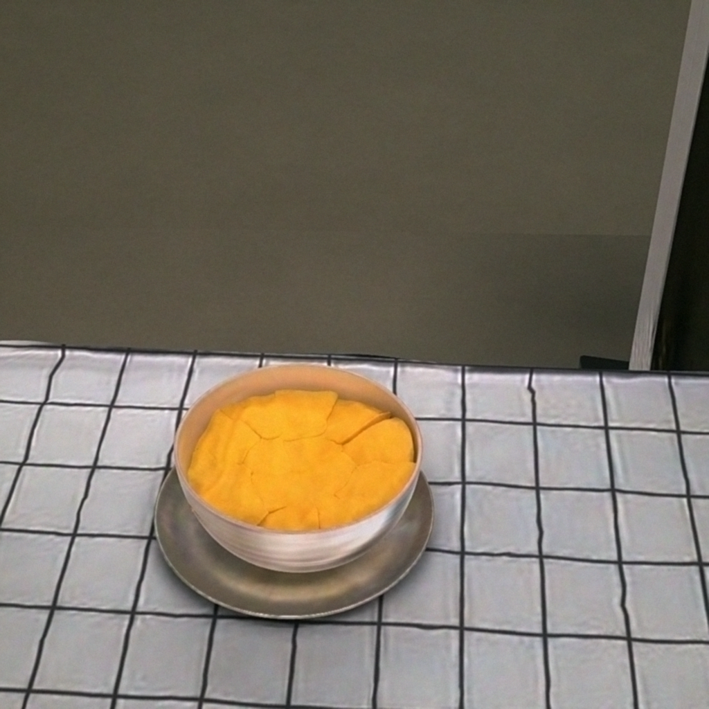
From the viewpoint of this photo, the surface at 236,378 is 27.6 inches away.
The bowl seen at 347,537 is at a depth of 24.8 inches.
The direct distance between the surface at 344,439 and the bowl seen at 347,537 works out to 2.7 inches.
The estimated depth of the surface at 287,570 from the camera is 25.6 inches.
